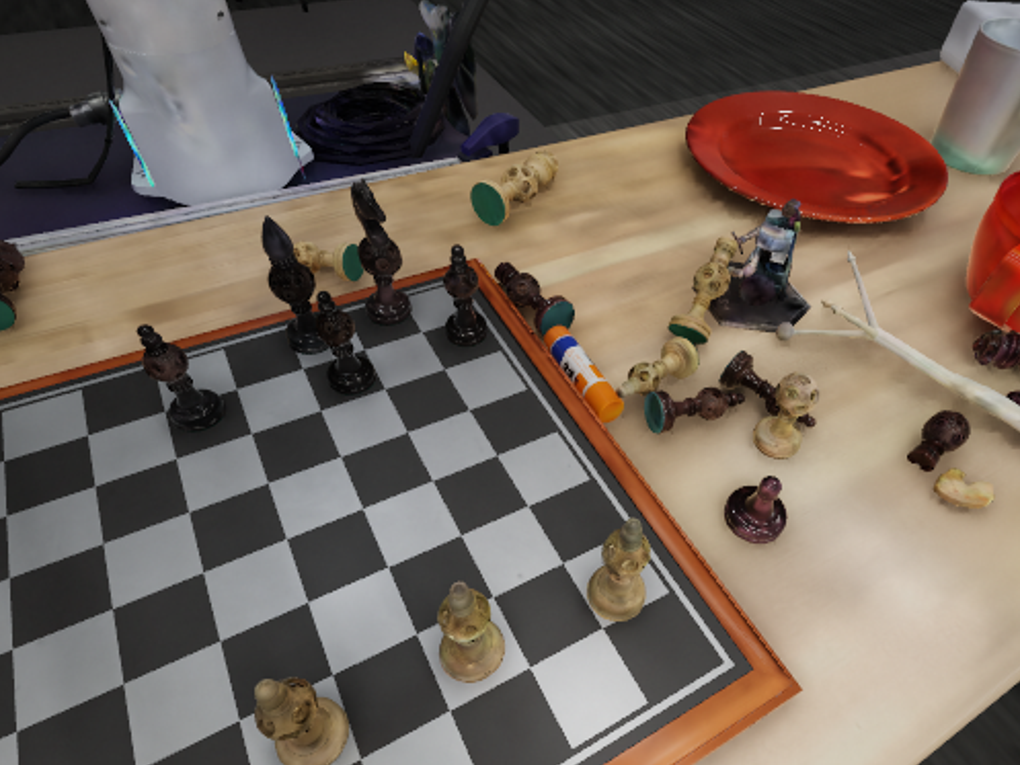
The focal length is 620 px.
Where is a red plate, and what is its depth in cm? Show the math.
Location: (881, 160)
Endpoints: (687, 124), (945, 189)
Size in the image = sqrt((945 - 687)^2 + (189 - 124)^2) = 266 px
Actual size ≈ 25.5 cm
Distance = focal length * actual size / size in the image = 620 * 25.5 / 266 = 59.4 cm
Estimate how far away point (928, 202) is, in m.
0.565
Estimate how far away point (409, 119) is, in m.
0.756
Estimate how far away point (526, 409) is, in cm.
38.5
